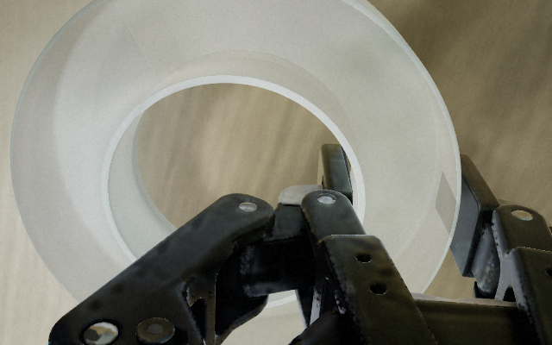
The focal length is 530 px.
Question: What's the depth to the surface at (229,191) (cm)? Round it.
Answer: 20 centimetres

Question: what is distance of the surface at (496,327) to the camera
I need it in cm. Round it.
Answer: 9 centimetres

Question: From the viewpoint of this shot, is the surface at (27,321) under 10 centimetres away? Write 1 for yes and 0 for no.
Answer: 0

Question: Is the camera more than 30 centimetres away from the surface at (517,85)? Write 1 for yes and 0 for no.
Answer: 0

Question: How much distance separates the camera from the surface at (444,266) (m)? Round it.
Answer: 0.21 metres

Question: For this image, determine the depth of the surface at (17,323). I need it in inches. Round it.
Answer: 9 inches

